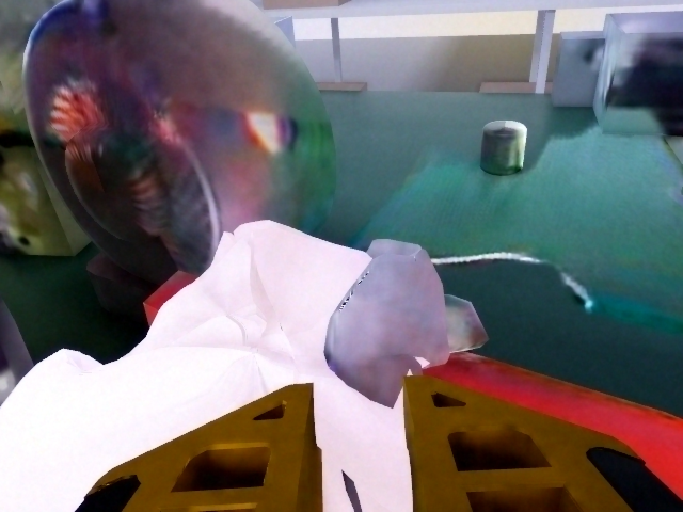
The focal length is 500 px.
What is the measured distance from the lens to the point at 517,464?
69 mm

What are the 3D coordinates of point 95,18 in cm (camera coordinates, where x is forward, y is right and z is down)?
(30.6, -14.9, -14.4)

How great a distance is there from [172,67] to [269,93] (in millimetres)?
58

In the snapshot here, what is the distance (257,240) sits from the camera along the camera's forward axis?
0.123 metres

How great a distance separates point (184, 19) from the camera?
0.297 metres

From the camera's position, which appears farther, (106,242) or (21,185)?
(21,185)

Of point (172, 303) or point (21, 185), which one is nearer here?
point (172, 303)

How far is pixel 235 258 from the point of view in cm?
12.5

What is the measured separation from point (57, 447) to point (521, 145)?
2.029 ft

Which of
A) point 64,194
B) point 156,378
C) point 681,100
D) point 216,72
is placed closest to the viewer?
point 156,378

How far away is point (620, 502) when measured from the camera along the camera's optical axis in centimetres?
5.1

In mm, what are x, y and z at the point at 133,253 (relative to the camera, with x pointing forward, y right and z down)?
(398, -164, -2)

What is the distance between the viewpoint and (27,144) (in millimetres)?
479

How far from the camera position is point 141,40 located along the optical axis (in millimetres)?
296

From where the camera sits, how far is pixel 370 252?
14.4 centimetres

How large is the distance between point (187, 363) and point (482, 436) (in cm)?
5.8

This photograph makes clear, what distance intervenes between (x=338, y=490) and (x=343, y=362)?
0.025 metres
